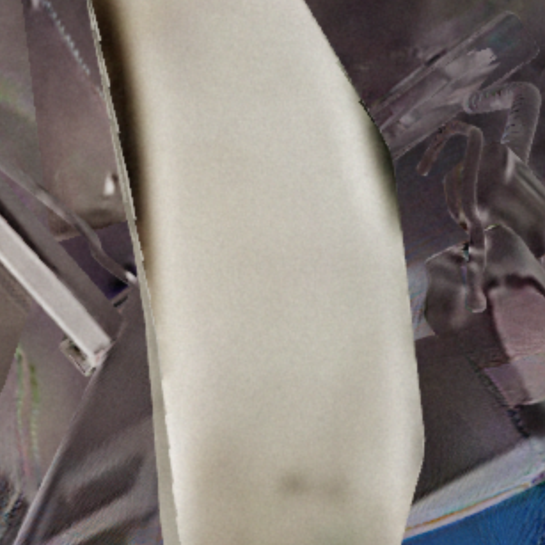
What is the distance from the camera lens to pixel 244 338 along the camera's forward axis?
0.09 m

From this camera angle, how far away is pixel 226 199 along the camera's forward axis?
8.8 cm

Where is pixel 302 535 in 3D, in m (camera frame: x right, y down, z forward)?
(0.003, 0.026, 0.103)

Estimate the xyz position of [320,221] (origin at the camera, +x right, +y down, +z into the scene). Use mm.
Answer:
(4, -4, 88)

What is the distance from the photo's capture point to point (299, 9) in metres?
0.08

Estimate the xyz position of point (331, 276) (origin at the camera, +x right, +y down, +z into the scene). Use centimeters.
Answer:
(0.5, 0.0, 9.0)

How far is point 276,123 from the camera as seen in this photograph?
0.09m

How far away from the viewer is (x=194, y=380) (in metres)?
0.10

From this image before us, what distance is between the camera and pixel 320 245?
3.51 inches

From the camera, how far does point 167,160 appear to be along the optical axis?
0.09 meters

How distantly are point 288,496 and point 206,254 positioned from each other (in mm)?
27

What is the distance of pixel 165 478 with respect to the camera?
0.334ft

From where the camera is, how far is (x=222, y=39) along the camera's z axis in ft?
0.27
